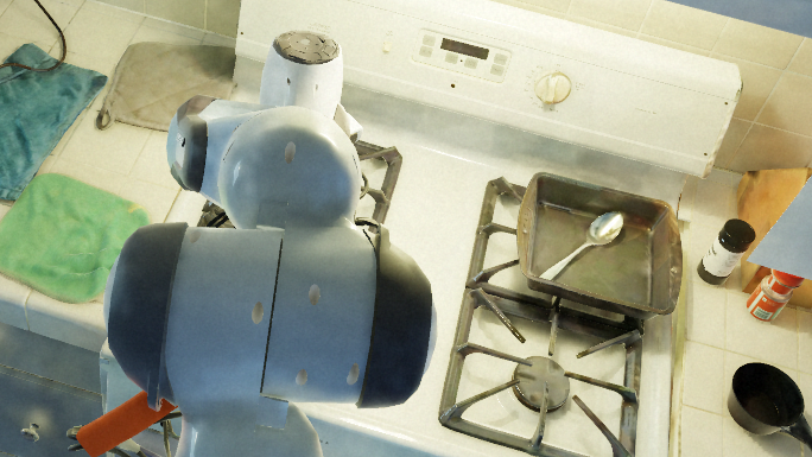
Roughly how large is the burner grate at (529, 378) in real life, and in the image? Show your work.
Real span: about 26.1 cm
Edge pixels: (449, 359), (639, 405)
Span in pixels = sqrt((639 - 449)^2 + (405 - 359)^2) = 195 px
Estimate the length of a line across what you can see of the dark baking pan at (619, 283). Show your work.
Real span: about 24.1 cm
Edge pixels: (516, 227), (682, 267)
Span in pixels = sqrt((682 - 516)^2 + (267 - 227)^2) = 171 px
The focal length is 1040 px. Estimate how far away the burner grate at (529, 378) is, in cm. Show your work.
Distance = focal length * real span / span in pixels = 1040 * 26.1 / 195 = 139.2 cm
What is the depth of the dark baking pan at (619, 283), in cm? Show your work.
Distance = focal length * real span / span in pixels = 1040 * 24.1 / 171 = 146.6 cm
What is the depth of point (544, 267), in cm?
151.0
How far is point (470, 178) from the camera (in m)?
1.658
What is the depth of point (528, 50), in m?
1.516
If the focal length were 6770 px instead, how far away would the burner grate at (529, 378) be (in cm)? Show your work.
Distance = focal length * real span / span in pixels = 6770 * 26.1 / 195 = 906.1 cm
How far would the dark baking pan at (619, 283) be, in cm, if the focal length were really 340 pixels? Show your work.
Distance = focal length * real span / span in pixels = 340 * 24.1 / 171 = 47.9 cm
